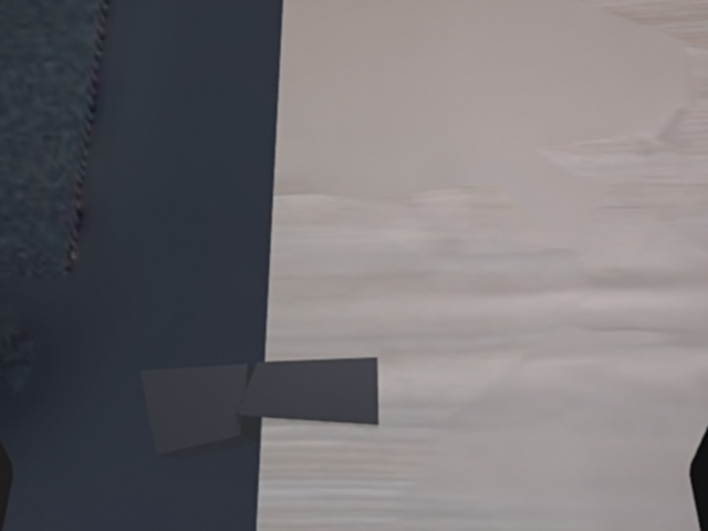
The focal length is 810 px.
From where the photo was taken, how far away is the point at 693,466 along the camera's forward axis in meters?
0.117

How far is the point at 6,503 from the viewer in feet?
0.381

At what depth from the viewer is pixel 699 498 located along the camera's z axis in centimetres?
11.5

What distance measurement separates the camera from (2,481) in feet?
0.378

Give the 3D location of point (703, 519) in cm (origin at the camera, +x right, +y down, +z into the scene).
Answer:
(4.9, 3.6, 11.4)

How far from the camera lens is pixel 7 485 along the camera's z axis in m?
0.117

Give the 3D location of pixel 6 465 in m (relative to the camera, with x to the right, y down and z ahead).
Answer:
(-0.050, 0.029, 0.116)

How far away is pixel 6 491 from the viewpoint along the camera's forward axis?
4.57 inches

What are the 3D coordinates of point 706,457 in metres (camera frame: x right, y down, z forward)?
(0.049, 0.027, 0.113)

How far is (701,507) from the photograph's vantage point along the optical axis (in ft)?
0.375

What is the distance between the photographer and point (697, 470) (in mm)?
116

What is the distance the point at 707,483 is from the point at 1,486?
0.326ft

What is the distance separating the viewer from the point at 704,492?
11.4 centimetres
